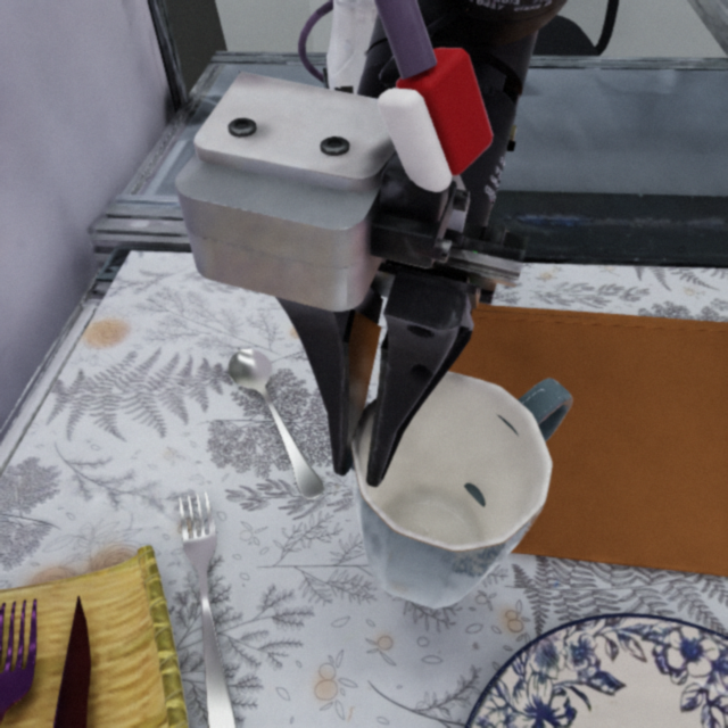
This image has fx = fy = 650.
1. Quick one: depth of pixel [266, 511]? A rough figure will do. Tell me briefly.
The camera depth at pixel [266, 511] is 45 cm.
2. What's the distance from my viewpoint to the dark purple knife at [71, 712]? A rough figure will do. Answer in a sentence.
From the lens, the dark purple knife at [71, 712] is about 34 cm away.
3. Determine the distance from the silver fork at [197, 554] to the silver spoon at [248, 373]. A rough figure will do. Answer in a sentence.
The Euclidean distance from the silver fork at [197, 554] to the silver spoon at [248, 373] measures 16 cm.
